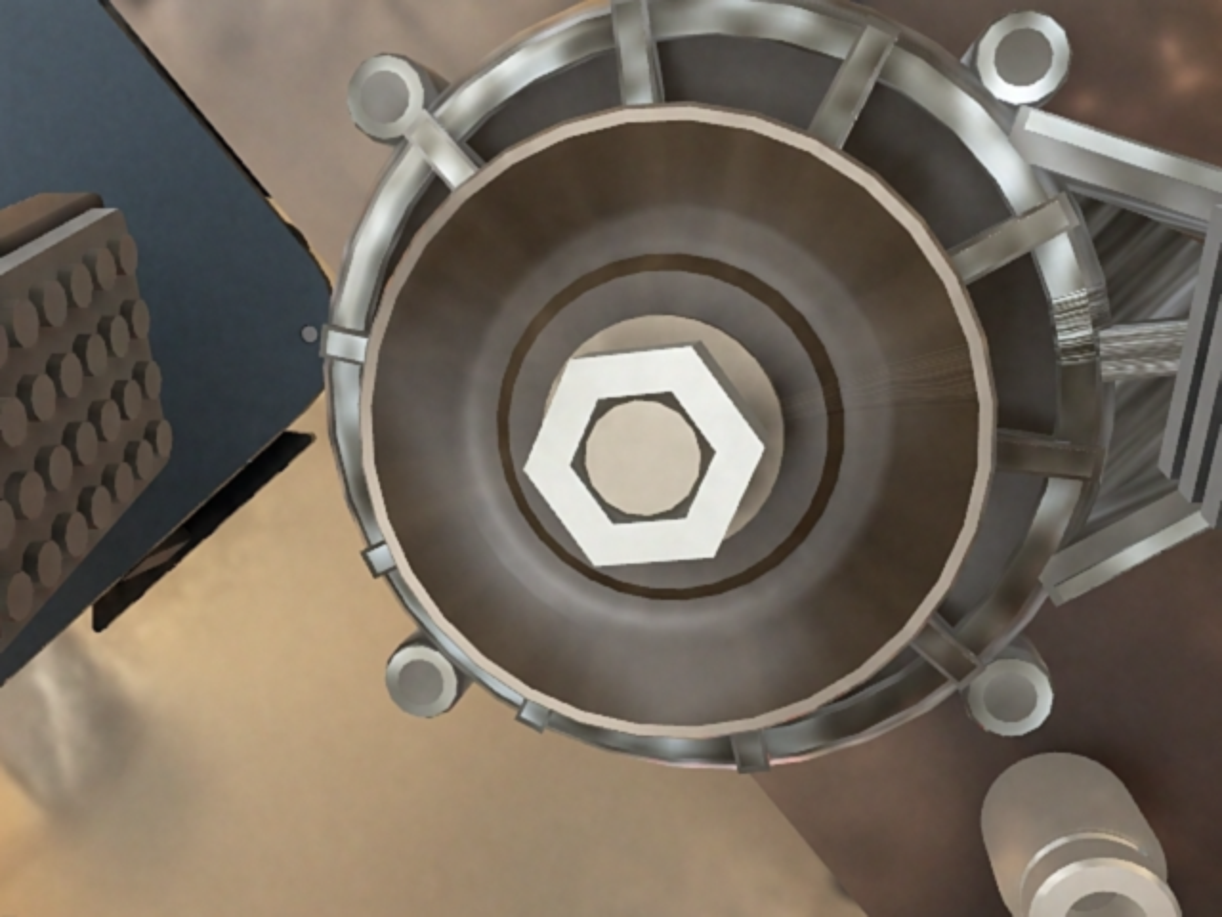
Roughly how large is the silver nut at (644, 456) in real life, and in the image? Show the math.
Physical size ≈ 2.5 cm
Edges: (599, 565), (693, 340)
Apparent size = √((693 - 599)² + (565 - 340)²) = 244 px
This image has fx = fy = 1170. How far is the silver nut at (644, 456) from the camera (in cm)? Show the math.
Distance from the camera = focal length · physical size / apparent size = 1170 · 2.5 / 244 = 12.0 cm
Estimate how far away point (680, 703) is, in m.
0.142
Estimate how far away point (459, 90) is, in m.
0.173
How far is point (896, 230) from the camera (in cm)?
12.8
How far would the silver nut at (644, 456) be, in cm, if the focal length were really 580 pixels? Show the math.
Distance from the camera = focal length · physical size / apparent size = 580 · 2.5 / 244 = 5.9 cm
